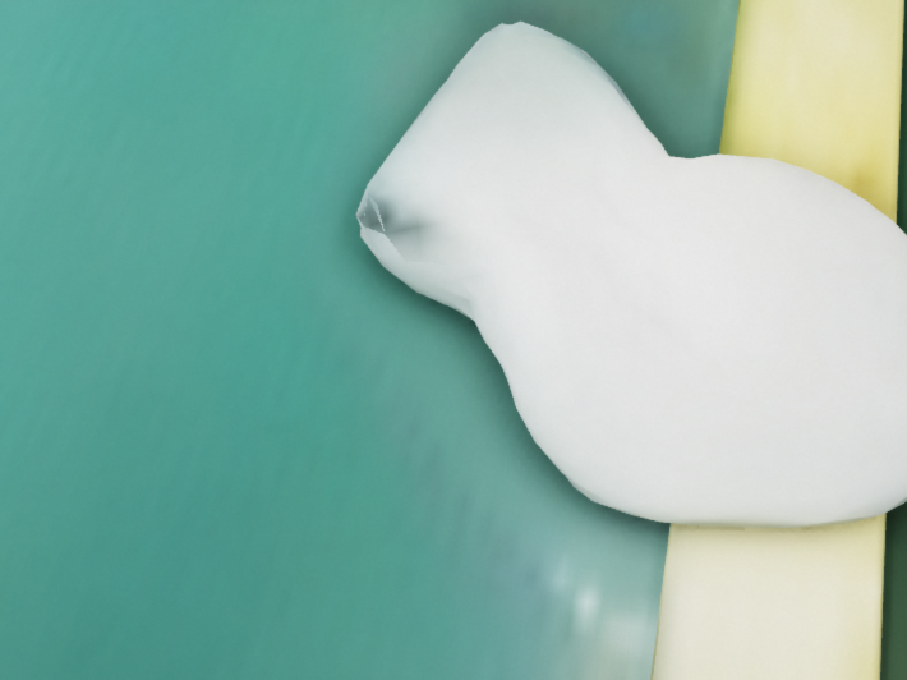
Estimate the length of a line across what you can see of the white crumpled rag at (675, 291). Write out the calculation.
Real size ≈ 6.3 cm
Edge pixels: (573, 486), (746, 157)
Size in the image = √((746 − 573)² + (486 − 157)²) = 372 px
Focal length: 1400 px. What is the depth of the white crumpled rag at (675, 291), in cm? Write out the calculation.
Depth = focal length × real size / size in the image = 1400 × 6.3 / 372 = 23.7 cm
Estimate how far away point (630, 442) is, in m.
0.213
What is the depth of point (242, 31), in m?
0.291
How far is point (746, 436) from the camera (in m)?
0.213
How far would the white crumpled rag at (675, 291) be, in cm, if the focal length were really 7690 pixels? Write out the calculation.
Depth = focal length × real size / size in the image = 7690 × 6.3 / 372 = 130.2 cm
